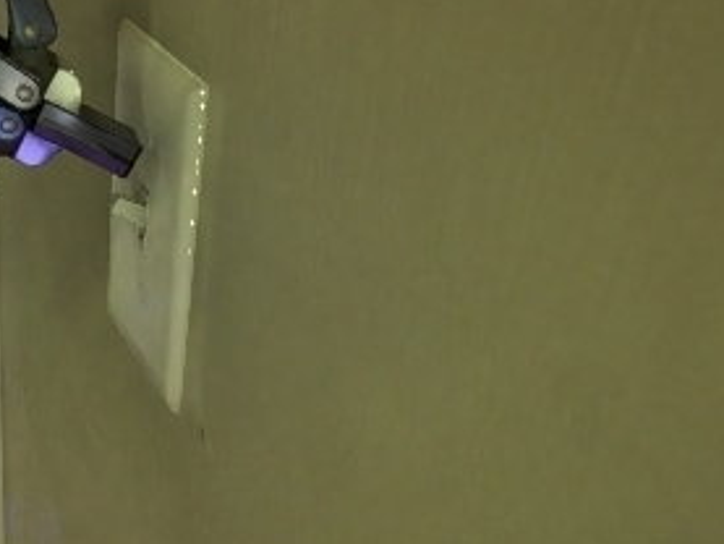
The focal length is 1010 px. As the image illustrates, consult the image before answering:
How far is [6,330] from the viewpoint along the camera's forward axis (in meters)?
0.671

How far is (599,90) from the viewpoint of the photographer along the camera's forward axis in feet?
0.592

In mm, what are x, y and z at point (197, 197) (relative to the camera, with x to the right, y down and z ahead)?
(-56, -25, 339)

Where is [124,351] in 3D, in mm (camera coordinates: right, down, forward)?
(-104, 35, 434)

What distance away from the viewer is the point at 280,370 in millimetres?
297

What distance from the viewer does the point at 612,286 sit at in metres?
0.180

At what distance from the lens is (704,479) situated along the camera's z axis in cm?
16.6

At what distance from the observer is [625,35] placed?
0.175 m

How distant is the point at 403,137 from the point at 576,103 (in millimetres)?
54

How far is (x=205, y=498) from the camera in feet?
1.190

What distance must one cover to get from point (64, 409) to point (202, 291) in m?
0.239

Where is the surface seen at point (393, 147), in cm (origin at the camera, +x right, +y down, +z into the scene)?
(0.6, -2.7, 23.6)

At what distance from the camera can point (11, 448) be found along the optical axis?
0.704 meters

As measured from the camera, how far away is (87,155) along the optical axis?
0.343 m
